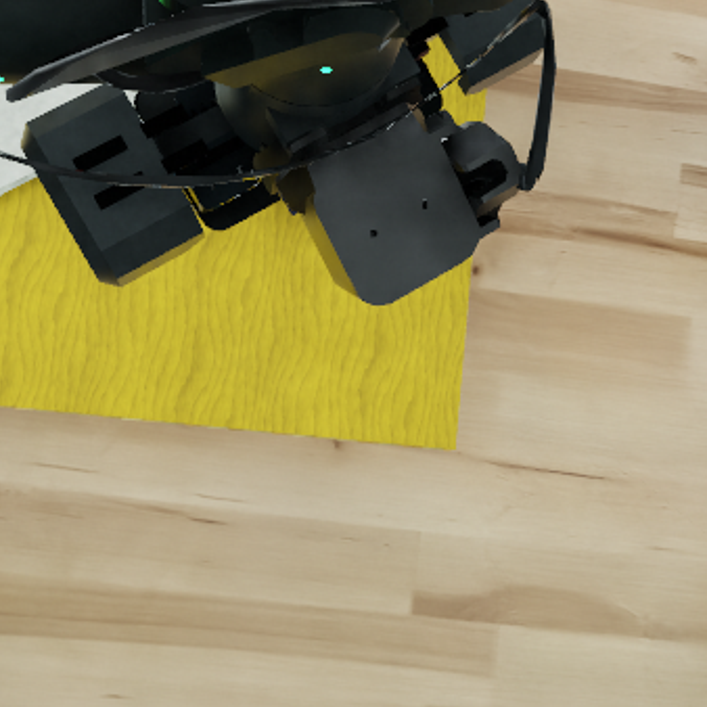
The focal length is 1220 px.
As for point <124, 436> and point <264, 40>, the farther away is point <124, 436>.
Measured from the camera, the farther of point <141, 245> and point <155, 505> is point <155, 505>.
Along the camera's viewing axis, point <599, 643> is 658 mm out.
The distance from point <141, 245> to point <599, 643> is 373 mm.
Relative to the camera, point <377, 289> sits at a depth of 402 mm.
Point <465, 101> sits 571 mm from the camera.
